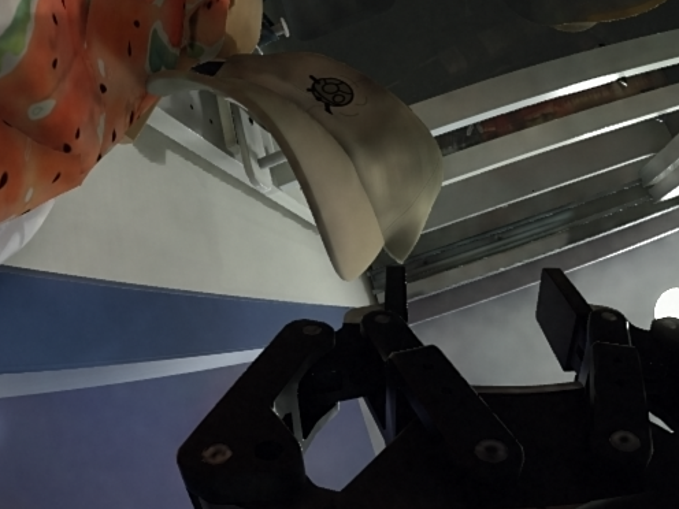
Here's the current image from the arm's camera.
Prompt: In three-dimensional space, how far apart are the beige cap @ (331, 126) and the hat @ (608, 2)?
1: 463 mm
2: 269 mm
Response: 1: 463 mm

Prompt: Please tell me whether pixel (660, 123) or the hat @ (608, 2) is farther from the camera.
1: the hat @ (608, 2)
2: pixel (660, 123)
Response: 2: pixel (660, 123)

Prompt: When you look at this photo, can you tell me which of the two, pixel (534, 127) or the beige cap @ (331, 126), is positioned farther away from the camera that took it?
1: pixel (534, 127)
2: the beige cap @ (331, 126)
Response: 1: pixel (534, 127)

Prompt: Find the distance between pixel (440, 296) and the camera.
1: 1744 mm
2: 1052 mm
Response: 2: 1052 mm

